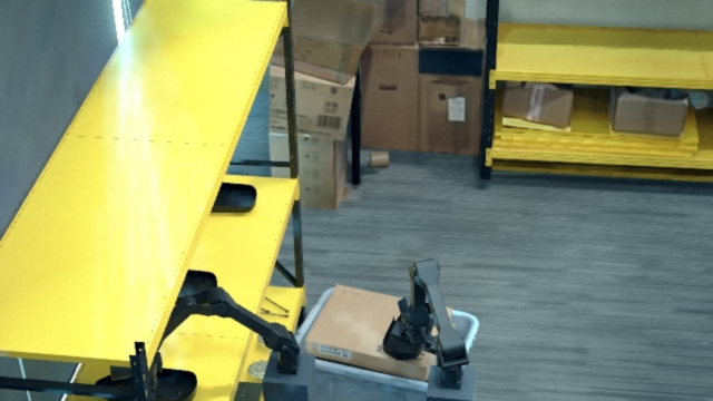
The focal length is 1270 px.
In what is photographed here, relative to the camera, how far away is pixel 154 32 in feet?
14.13

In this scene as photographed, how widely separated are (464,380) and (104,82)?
1467 mm

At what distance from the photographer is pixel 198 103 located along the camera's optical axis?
392.6 centimetres

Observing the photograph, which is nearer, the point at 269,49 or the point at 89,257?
the point at 89,257

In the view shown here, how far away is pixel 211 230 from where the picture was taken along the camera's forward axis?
4.64 meters

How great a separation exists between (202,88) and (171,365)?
888mm

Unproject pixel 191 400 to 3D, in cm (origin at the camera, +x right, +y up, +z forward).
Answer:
(-50.3, -60.8, 385.8)

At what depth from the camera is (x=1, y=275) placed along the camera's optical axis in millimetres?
3243

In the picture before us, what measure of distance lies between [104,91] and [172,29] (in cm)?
44.4

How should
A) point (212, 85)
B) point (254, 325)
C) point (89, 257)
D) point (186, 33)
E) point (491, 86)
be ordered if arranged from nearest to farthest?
1. point (89, 257)
2. point (254, 325)
3. point (212, 85)
4. point (186, 33)
5. point (491, 86)

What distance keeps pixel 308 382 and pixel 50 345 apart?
1030 mm

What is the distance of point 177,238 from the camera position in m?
3.36

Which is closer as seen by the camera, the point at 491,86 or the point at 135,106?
the point at 135,106

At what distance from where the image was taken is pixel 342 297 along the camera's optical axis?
4.59 m

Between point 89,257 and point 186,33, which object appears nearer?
point 89,257

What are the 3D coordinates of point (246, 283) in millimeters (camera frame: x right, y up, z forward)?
(-379, -287, 4386)

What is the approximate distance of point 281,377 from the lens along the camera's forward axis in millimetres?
3869

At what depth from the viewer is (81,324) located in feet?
10.12

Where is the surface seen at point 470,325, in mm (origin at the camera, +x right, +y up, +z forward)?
(412, -453, 4584)

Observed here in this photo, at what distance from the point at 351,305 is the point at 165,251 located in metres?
1.35

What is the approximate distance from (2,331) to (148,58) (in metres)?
1.36

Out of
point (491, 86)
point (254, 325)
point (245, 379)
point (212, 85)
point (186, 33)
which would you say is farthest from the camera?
point (491, 86)

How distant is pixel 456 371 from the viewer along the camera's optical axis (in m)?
3.77
